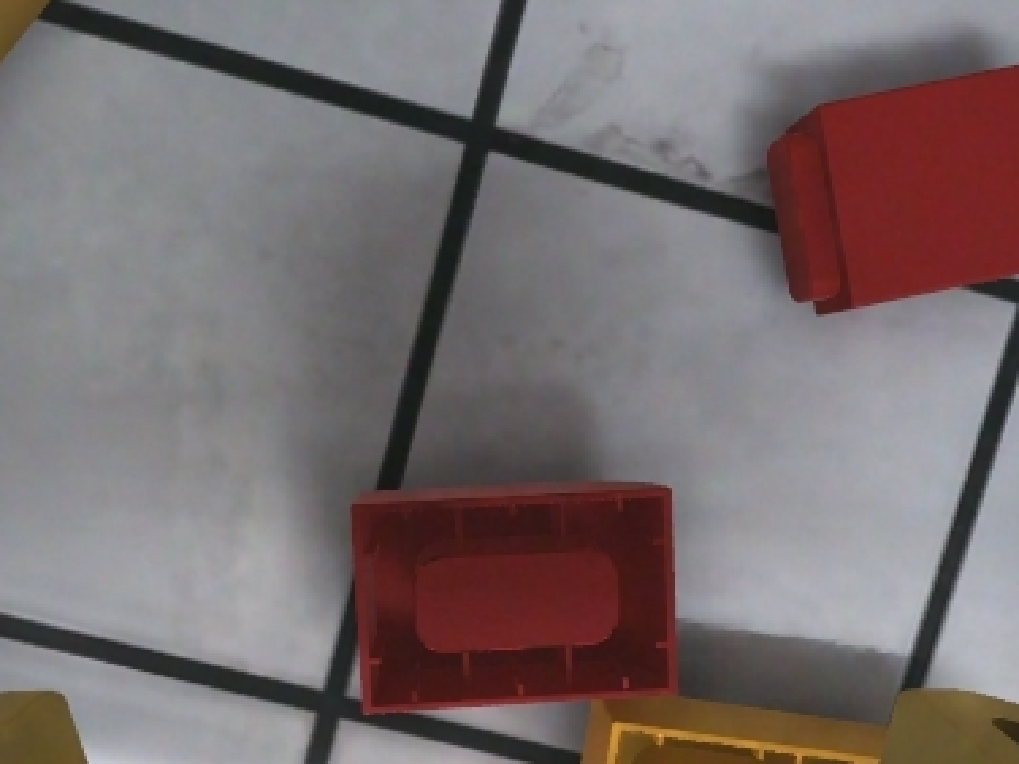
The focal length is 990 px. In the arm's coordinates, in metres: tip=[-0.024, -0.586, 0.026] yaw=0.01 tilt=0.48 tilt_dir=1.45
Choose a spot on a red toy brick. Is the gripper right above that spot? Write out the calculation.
Red toy brick: pixel (565, 567)
Where the gripper would land: (470, 609)
Error right in the picture ≈ 0.015 m
Error up in the picture ≈ 0.006 m
Picture right, in the arm's axes = (cos(yaw), sin(yaw)) = (cos(0.01), sin(0.01)) = (1.000, 0.010)
Picture up, in the arm's axes = (-sin(yaw), cos(yaw)) = (-0.010, 1.000)
Move = error right × picture right + error up × picture up = 0.015 × (1.000, 0.010) + 0.006 × (-0.010, 1.000) = (0.015, 0.006) m
New position = tip + move = (-0.024, -0.586) + (0.015, 0.006) = (-0.009, -0.580) m
Length of the move = √(0.015² + 0.006²) = 0.016 m
Lined up (within 0.02 m)? 0.016 < 0.02, so yes
